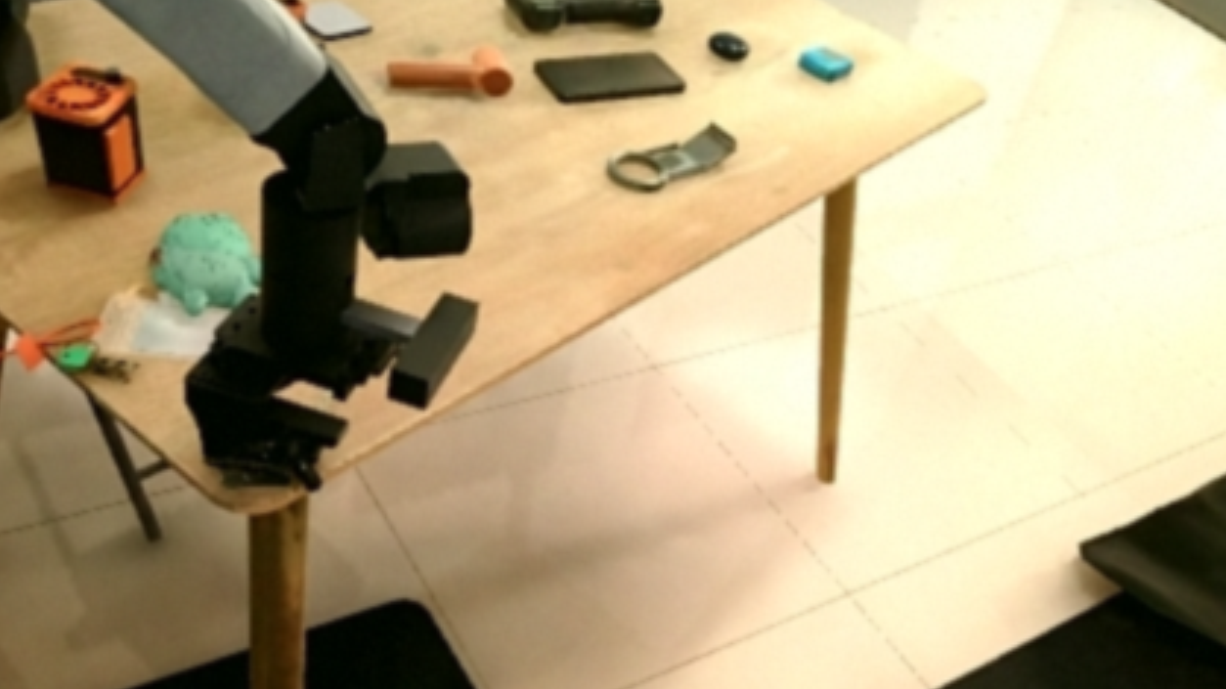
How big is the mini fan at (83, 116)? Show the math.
Actual size: about 11.1 cm
Edge pixels: (78, 61), (92, 195)
Apparent size = sqrt((92 - 78)^2 + (195 - 61)^2) = 135 px
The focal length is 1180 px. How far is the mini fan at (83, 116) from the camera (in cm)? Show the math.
Distance from the camera = focal length * actual size / apparent size = 1180 * 11.1 / 135 = 97.0 cm
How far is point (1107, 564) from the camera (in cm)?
203.1
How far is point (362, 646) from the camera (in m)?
1.635
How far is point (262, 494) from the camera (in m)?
0.818
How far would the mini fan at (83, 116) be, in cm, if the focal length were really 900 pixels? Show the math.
Distance from the camera = focal length * actual size / apparent size = 900 * 11.1 / 135 = 74.0 cm
